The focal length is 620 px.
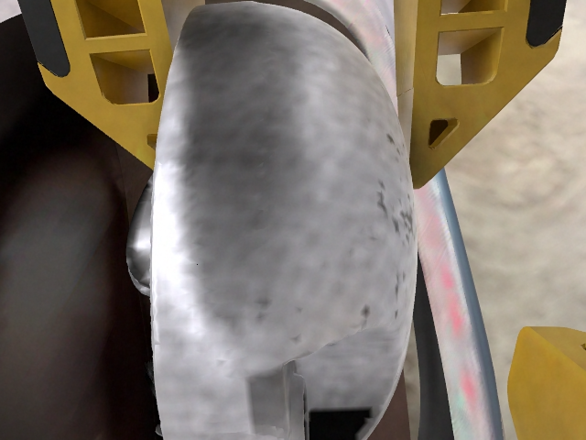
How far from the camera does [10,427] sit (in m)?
0.324

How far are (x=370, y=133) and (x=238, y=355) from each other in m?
0.041

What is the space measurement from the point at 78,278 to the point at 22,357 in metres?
0.064

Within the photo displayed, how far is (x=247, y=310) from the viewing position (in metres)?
0.083

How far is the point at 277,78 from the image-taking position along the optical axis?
0.324 ft

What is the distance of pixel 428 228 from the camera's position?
0.224 metres

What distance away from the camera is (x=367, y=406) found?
108 millimetres

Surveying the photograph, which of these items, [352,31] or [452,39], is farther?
[352,31]

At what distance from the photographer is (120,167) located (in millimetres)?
459

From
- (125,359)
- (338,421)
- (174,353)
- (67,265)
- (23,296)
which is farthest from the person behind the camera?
(125,359)

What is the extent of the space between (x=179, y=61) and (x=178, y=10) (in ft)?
0.079

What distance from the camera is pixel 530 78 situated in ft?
0.370

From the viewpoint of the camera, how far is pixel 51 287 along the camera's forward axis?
1.211 ft

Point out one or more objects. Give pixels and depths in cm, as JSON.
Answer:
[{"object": "rounded grey metal component", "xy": [284, 173], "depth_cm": 8.9}]

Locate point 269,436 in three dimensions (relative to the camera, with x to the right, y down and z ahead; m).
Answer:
(-0.003, 0.030, 0.087)

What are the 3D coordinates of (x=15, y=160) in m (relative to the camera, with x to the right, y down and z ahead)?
(-0.166, -0.035, 0.369)

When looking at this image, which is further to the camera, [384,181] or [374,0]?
[374,0]
